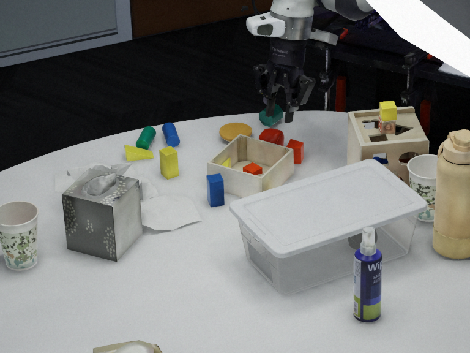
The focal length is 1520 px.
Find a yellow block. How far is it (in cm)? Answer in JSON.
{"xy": [172, 170], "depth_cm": 318.9}
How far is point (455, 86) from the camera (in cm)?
495.2
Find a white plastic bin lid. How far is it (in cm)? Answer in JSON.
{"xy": [303, 219], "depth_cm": 283.8}
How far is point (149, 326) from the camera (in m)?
2.766
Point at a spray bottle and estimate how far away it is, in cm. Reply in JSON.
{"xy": [366, 273], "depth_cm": 269.7}
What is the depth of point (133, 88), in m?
4.997
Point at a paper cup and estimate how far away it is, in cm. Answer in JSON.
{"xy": [23, 243], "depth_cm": 288.7}
